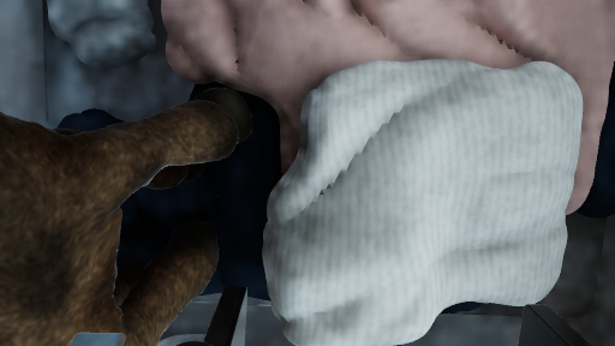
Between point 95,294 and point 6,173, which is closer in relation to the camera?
point 6,173

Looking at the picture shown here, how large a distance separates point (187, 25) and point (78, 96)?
10.9cm

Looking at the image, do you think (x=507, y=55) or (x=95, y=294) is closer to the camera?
(x=95, y=294)

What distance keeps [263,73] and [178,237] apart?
3.85 inches

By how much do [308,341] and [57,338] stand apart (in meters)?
0.094

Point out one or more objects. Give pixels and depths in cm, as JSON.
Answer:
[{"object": "white knit cloth", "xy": [392, 221], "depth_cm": 20.5}]

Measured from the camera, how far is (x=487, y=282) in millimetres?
239

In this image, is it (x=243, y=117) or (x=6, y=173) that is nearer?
(x=6, y=173)

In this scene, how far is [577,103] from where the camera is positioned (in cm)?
22.6

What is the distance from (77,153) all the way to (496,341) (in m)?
0.251

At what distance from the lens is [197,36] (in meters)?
0.236

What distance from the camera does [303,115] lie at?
0.227 meters

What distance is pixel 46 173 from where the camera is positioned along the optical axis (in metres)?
0.161

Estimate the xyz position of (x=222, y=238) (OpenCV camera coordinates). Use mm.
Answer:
(-49, 38, 284)

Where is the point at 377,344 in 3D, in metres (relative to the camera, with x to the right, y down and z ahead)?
(0.029, 0.071, 0.203)

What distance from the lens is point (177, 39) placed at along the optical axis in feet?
0.808

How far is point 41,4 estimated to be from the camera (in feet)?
0.948

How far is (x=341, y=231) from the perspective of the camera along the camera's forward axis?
0.663ft
